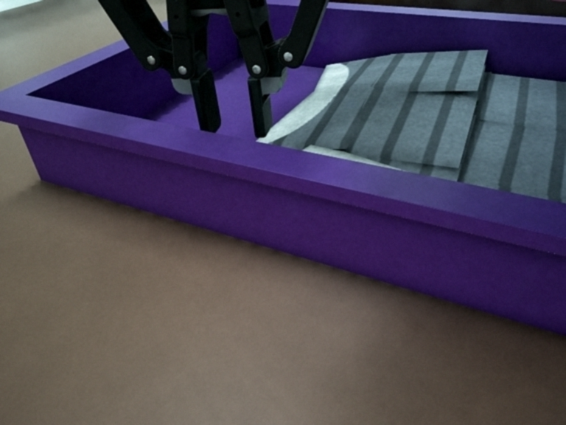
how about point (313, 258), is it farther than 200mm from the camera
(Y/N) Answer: Y
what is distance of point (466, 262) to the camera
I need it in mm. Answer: 203mm or so.
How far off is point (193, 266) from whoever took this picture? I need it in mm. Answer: 248mm or so.
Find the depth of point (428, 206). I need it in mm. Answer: About 180mm.
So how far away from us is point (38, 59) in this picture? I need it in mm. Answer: The depth is 546mm.
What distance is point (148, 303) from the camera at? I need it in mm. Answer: Somewhere near 229mm.
